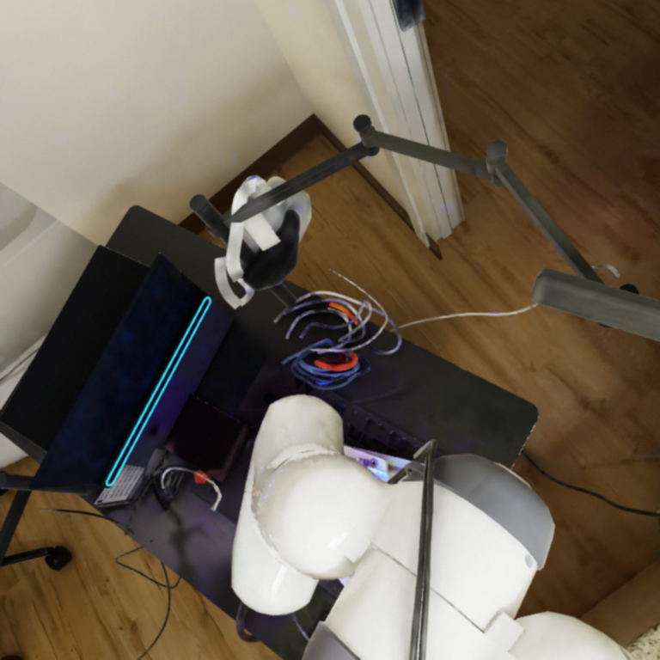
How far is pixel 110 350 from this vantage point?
0.968m

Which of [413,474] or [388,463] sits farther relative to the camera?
[388,463]

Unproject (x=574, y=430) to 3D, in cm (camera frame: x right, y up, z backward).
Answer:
(67.0, -27.7, -173.8)

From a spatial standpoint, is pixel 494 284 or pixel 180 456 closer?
pixel 180 456

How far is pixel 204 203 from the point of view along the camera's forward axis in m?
0.906

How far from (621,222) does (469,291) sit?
0.481 meters

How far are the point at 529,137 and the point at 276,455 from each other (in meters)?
1.703

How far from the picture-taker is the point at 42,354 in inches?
49.57

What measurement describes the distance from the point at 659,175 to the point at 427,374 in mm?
1192

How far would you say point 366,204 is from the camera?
213.2 centimetres

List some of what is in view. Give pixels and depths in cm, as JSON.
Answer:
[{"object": "black cable", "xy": [587, 491], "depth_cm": 150.6}, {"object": "black flat panel", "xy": [113, 322], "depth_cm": 123.1}, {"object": "dark flat slab", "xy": [216, 434], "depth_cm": 122.6}, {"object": "headset", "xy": [279, 230], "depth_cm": 109.2}]

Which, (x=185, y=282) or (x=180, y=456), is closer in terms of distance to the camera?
(x=185, y=282)

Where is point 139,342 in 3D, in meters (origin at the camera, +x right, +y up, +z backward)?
(-0.315, -0.021, -1.051)

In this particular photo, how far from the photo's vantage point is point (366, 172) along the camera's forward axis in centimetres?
207.8

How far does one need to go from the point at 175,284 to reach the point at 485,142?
1.363 metres

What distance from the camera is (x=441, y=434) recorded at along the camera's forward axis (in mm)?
1125

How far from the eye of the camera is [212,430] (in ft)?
4.039

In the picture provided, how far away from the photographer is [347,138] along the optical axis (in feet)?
6.455
